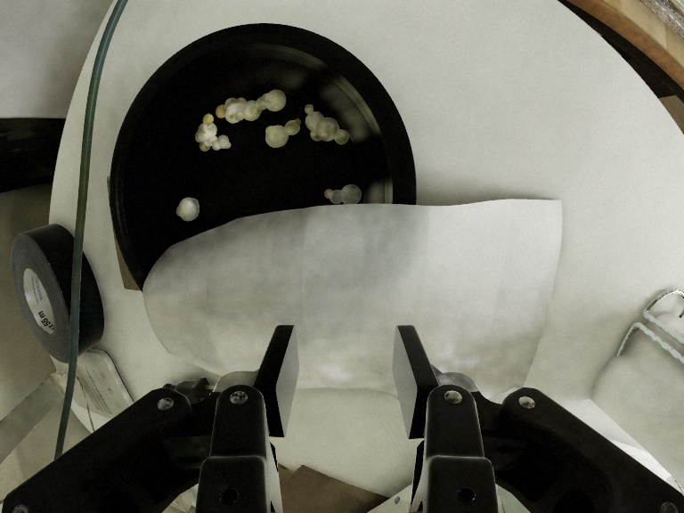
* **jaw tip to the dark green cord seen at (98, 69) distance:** 26.2 centimeters
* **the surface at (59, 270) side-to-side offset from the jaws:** 27.0 centimeters left
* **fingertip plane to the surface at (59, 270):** 8.8 centimeters
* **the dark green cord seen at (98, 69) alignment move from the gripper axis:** 18.8 centimeters left; 16.2 centimeters up
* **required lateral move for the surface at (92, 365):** left
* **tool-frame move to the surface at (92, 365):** 31.2 centimeters left; 13.9 centimeters down; 12.2 centimeters forward
